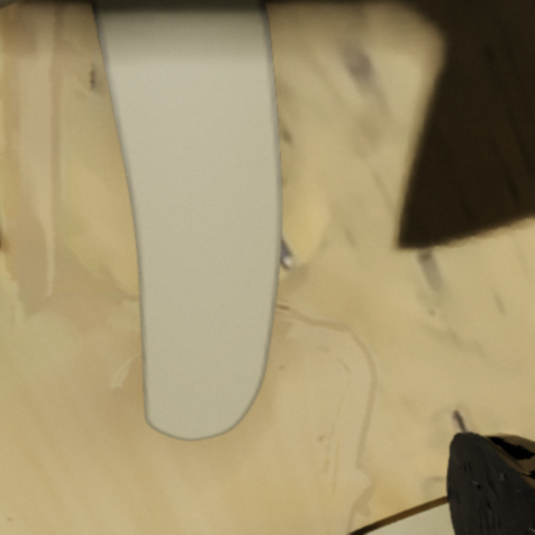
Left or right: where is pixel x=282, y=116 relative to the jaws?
That's right.
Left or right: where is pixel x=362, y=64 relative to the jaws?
That's right.
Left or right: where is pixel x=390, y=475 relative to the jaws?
That's right.
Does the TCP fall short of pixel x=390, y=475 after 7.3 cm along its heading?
No.
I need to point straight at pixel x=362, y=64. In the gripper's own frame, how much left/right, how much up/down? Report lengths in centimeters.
Move 2 cm right and 4 cm up.
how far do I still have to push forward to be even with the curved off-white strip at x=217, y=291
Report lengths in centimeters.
Roughly 3 cm.
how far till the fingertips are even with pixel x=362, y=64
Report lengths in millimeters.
It's 24 mm.
